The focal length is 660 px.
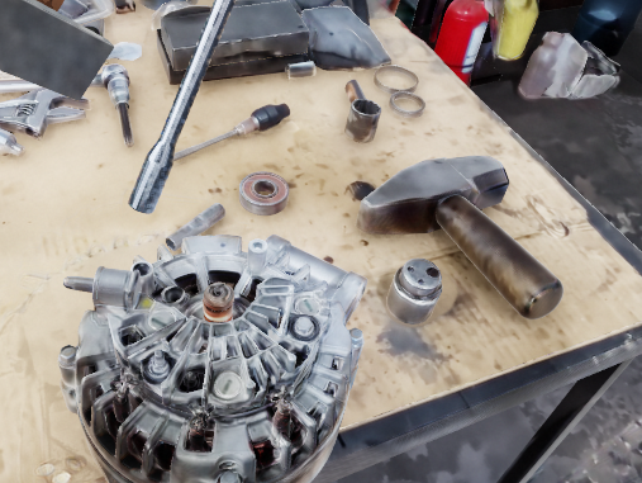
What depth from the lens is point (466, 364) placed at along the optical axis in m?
0.446

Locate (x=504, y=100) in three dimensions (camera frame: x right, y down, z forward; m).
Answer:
(0.541, -0.414, 1.954)

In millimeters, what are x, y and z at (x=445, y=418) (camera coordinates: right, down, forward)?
(79, 114, 422)

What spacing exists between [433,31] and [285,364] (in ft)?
5.302

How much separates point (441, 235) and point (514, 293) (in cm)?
9.5

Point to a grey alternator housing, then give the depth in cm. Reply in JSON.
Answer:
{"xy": [266, 349], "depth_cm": 25.4}

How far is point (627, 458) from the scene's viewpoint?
119.1 cm

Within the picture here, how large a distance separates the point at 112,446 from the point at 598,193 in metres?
1.662

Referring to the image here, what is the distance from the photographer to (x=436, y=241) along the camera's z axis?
0.524 m

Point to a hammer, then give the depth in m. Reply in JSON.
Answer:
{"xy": [440, 183], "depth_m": 0.514}

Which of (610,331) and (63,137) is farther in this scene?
(63,137)

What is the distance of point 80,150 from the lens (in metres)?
0.540

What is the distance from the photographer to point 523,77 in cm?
199.6

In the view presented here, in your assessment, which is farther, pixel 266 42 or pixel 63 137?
pixel 266 42

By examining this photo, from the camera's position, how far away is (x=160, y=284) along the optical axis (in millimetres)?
301

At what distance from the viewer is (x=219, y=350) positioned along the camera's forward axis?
0.262 m

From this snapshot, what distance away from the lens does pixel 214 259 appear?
316 mm

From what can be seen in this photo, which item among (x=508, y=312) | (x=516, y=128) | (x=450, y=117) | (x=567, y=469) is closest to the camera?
(x=508, y=312)

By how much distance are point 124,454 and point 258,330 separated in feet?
0.249
